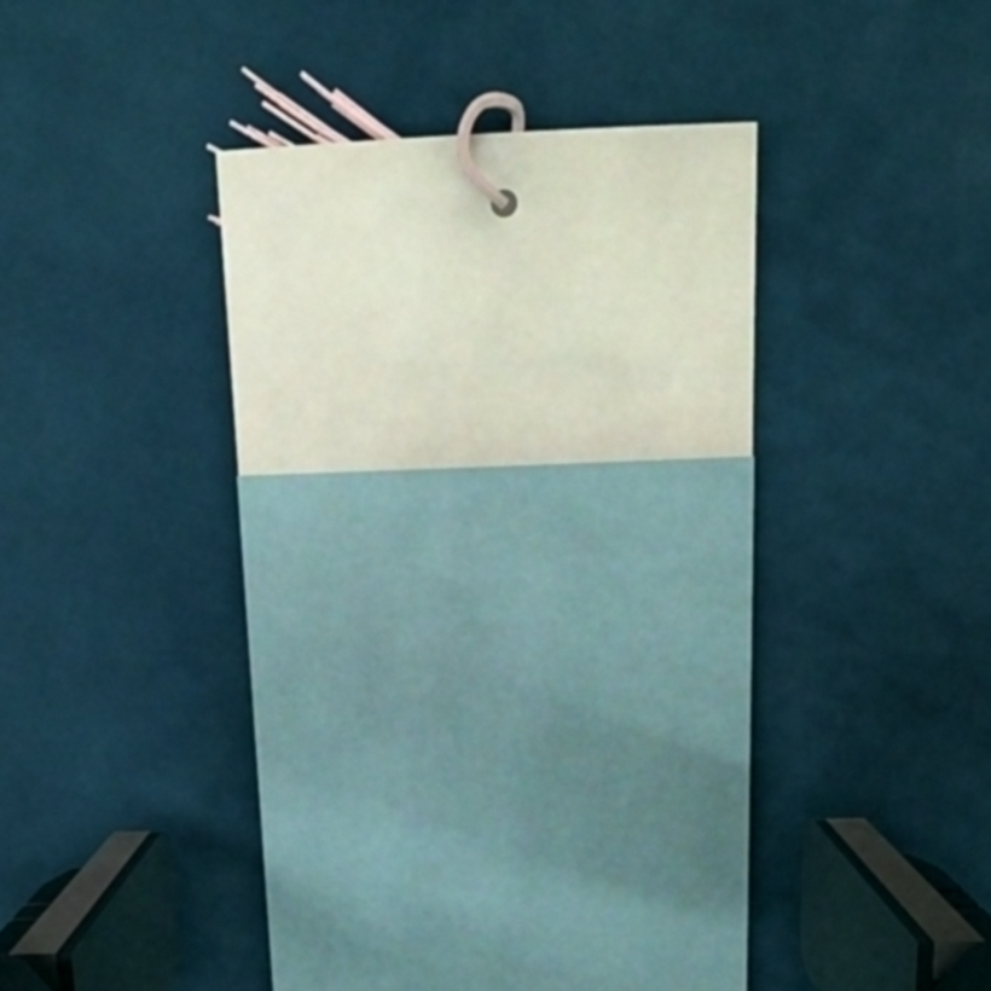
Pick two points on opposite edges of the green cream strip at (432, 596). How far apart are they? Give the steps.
Real span ~ 6.9 cm
Edge pixels: (245, 595), (751, 599)
Apparent span = sqrt((751 - 245)**2 + (599 - 595)**2) = 506 px
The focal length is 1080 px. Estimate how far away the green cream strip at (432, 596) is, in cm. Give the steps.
Depth = focal length * real span / apparent span = 1080 * 6.9 / 506 = 14.7 cm
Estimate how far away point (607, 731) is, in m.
0.15
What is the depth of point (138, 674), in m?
0.15
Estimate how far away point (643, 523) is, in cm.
14.4
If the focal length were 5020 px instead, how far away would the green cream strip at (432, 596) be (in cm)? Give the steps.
Depth = focal length * real span / apparent span = 5020 * 6.9 / 506 = 68.5 cm
